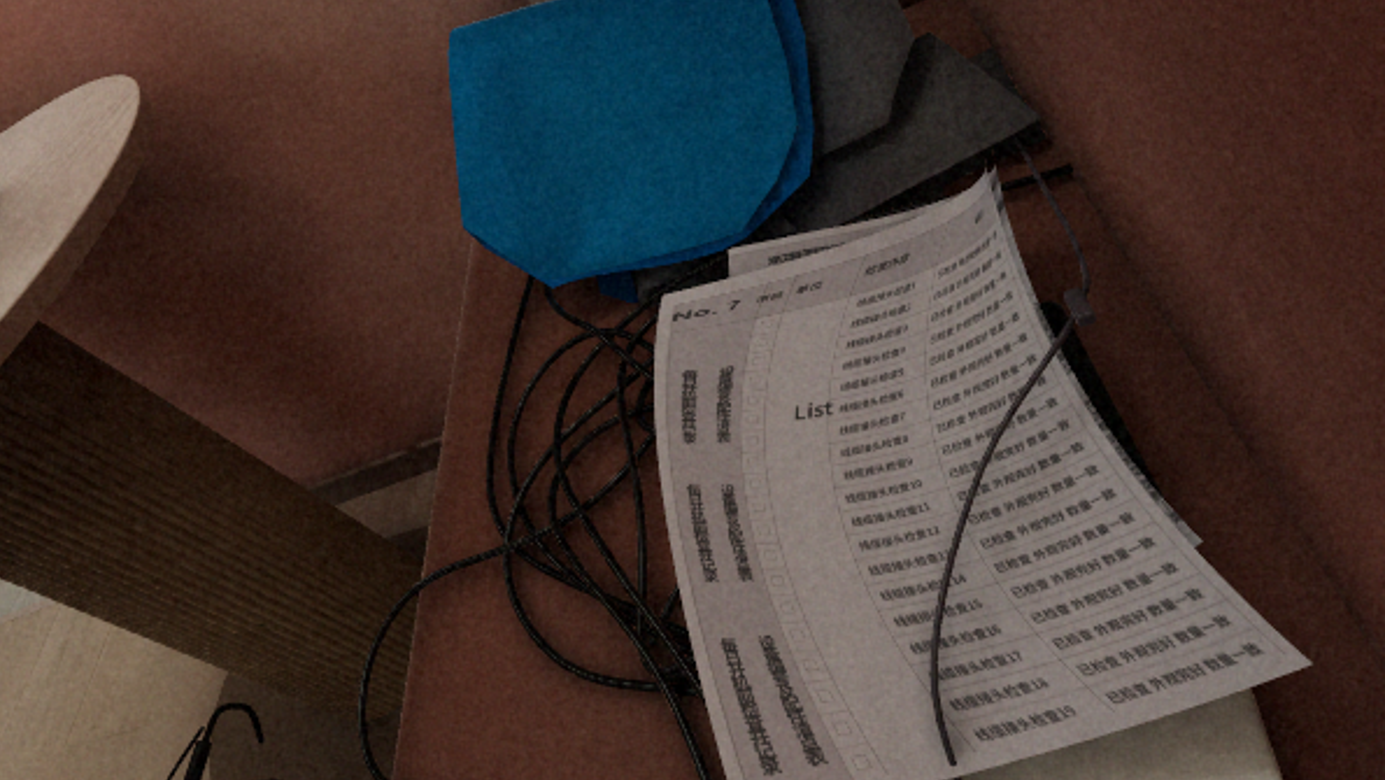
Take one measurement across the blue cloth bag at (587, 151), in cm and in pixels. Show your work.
True size ≈ 30.3 cm
Endpoints: (459, 182), (809, 98)
Apparent size = √((809 − 459)² + (182 − 98)²) = 360 px
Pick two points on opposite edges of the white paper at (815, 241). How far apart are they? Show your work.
True size ≈ 12.3 cm
Endpoints: (729, 263), (921, 215)
Apparent size = √((921 − 729)² + (263 − 215)²) = 198 px
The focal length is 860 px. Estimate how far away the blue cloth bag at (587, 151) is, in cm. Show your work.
Distance from the camera = focal length × true size ÷ apparent size = 860 × 30.3 ÷ 360 = 72.4 cm
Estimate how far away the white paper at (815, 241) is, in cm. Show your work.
Distance from the camera = focal length × true size ÷ apparent size = 860 × 12.3 ÷ 198 = 53.4 cm
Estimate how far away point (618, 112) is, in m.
0.699
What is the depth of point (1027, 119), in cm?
59.6
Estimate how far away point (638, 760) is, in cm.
48.7
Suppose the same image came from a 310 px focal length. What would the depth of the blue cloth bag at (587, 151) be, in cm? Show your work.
Distance from the camera = focal length × true size ÷ apparent size = 310 × 30.3 ÷ 360 = 26.1 cm
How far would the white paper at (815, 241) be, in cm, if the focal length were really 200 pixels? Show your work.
Distance from the camera = focal length × true size ÷ apparent size = 200 × 12.3 ÷ 198 = 12.4 cm
